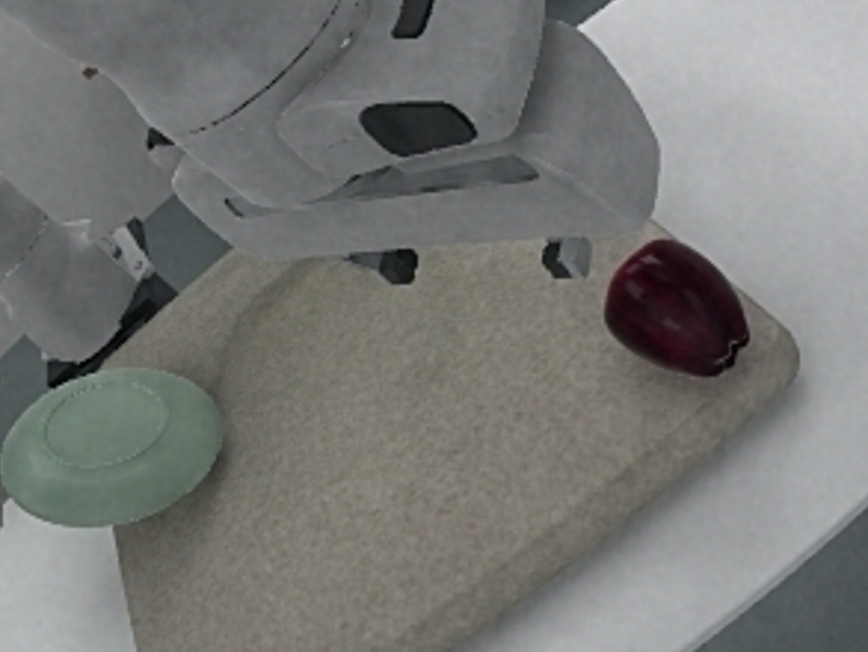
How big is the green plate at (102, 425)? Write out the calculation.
Real size ≈ 17.7 cm
Edges: (3, 483), (219, 411)
Size in the image = √((219 − 3)² + (483 − 411)²) = 228 px
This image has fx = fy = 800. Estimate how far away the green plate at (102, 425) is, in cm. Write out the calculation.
Depth = focal length × real size ÷ size in the image = 800 × 17.7 ÷ 228 = 62.1 cm
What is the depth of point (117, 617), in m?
0.649
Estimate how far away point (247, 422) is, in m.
0.604
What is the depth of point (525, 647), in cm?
44.5
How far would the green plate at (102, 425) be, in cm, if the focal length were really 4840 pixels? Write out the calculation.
Depth = focal length × real size ÷ size in the image = 4840 × 17.7 ÷ 228 = 375.7 cm
